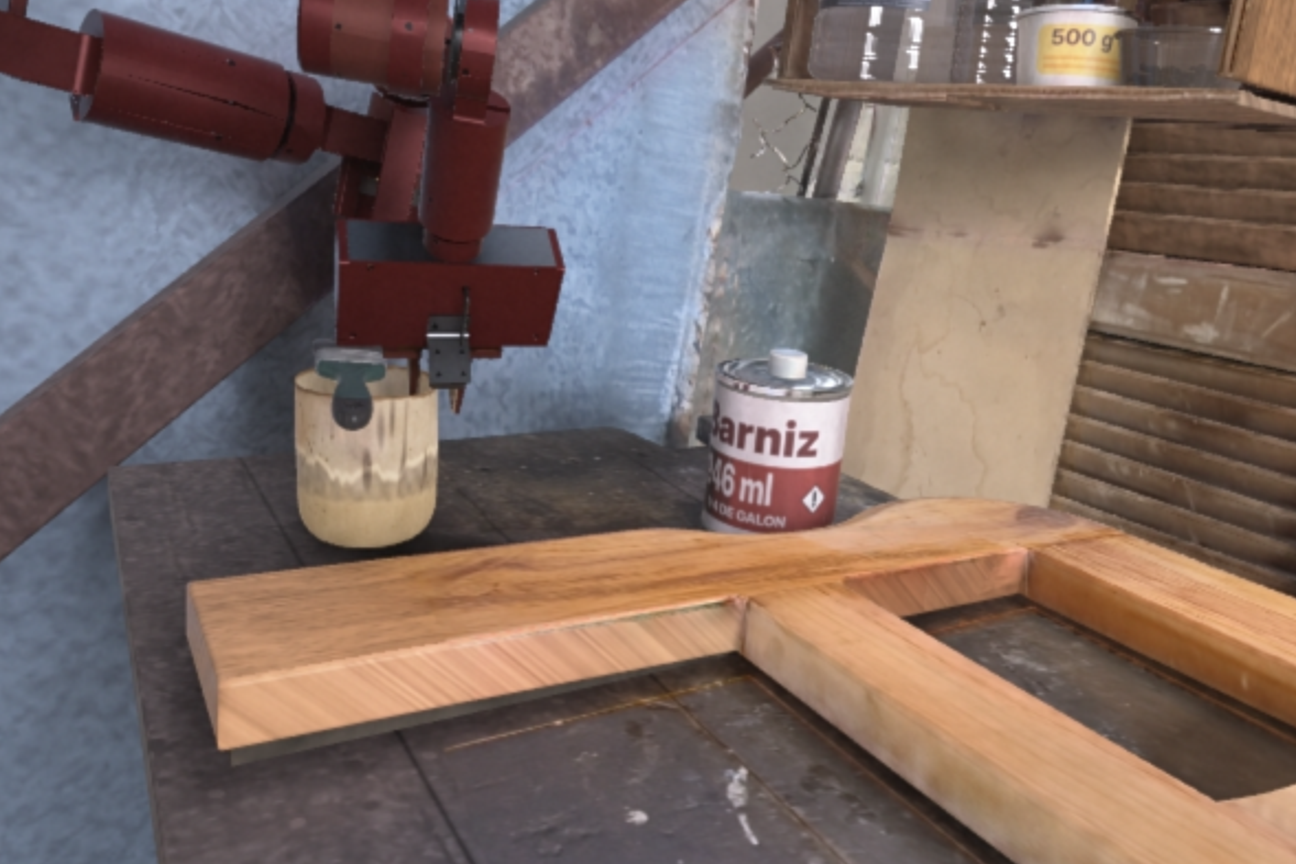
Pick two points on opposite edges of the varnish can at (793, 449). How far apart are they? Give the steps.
True span ~ 10.4 cm
Edge pixels: (708, 442), (842, 454)
Span in pixels = sqrt((842 - 708)**2 + (454 - 442)**2) = 135 px
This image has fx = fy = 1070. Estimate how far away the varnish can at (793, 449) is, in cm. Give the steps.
Depth = focal length * true span / span in pixels = 1070 * 10.4 / 135 = 82.4 cm
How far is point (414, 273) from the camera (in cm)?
67.4
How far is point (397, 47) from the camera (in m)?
0.56
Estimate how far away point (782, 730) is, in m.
0.57
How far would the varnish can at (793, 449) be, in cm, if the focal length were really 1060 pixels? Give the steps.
Depth = focal length * true span / span in pixels = 1060 * 10.4 / 135 = 81.7 cm
